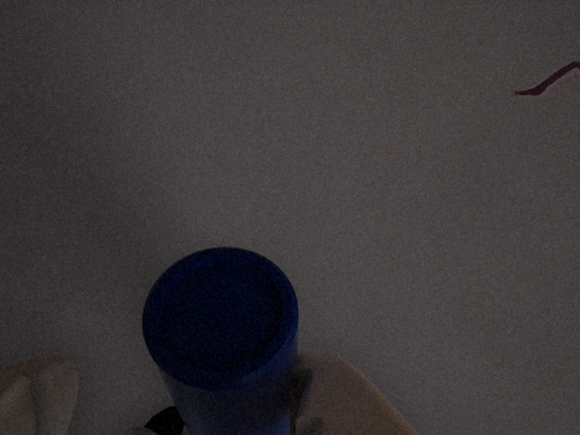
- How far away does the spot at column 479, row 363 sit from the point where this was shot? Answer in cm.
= 11.9
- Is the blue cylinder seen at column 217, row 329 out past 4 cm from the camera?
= yep
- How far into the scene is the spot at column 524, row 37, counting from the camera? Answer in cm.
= 17.2
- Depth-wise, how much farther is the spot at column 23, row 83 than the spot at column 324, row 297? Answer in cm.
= 3.5
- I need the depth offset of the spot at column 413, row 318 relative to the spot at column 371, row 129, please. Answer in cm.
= -2.9
